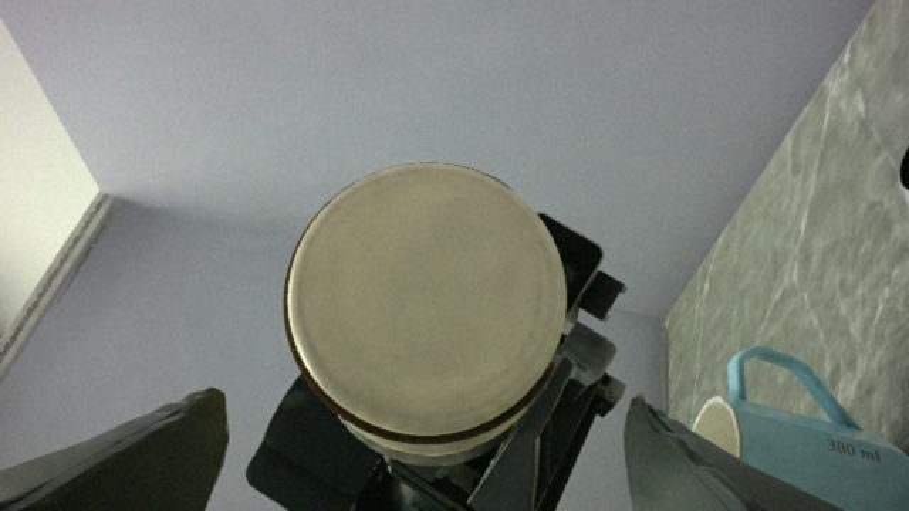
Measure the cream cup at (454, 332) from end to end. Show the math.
Physical size: about 6.6 cm
Edges: (326, 204), (528, 406)
Apparent size = sqrt((528 - 326)^2 + (406 - 204)^2) = 286 px
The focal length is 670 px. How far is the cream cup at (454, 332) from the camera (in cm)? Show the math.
Depth = focal length * physical size / apparent size = 670 * 6.6 / 286 = 15.5 cm
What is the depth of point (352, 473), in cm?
31.8
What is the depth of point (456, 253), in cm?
15.4
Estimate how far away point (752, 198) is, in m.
0.702
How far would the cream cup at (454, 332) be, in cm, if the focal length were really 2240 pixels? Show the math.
Depth = focal length * physical size / apparent size = 2240 * 6.6 / 286 = 51.7 cm
